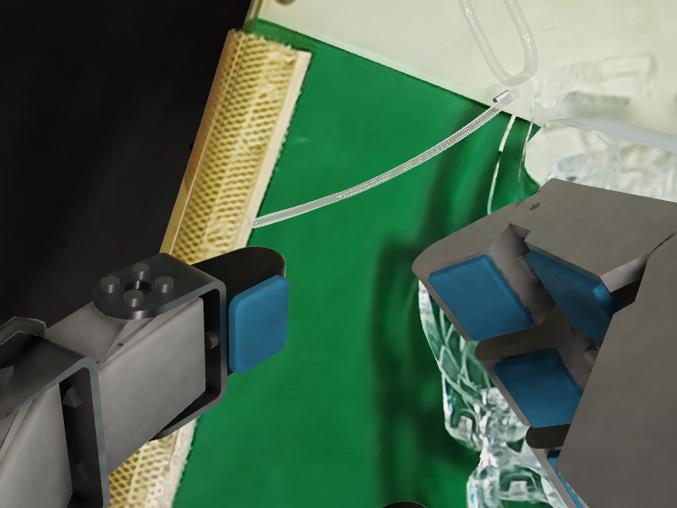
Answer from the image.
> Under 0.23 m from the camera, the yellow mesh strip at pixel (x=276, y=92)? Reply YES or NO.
NO
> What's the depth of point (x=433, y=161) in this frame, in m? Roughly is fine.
0.36
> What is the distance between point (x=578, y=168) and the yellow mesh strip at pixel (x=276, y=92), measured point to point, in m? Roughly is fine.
0.14
